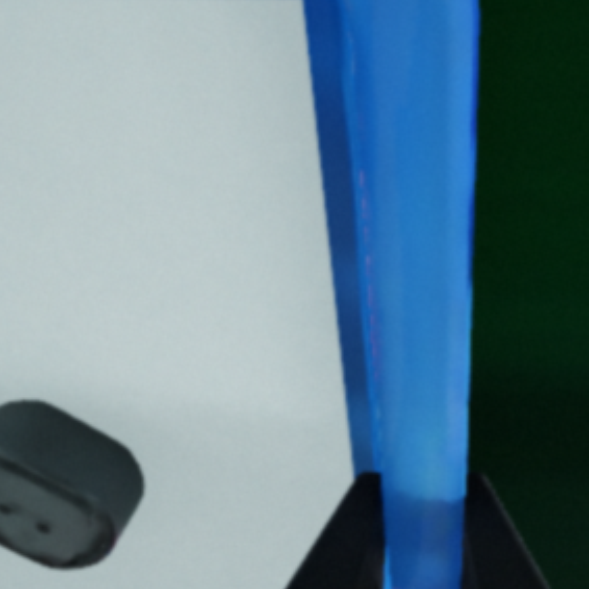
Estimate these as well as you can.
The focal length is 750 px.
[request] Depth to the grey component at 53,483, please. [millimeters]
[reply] 120 millimetres.
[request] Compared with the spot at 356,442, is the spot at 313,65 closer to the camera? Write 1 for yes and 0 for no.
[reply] 1
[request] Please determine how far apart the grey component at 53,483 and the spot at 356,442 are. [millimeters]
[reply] 47 millimetres.
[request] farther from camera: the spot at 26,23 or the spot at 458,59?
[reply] The spot at 26,23.
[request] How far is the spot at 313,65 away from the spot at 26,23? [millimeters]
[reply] 32 millimetres.
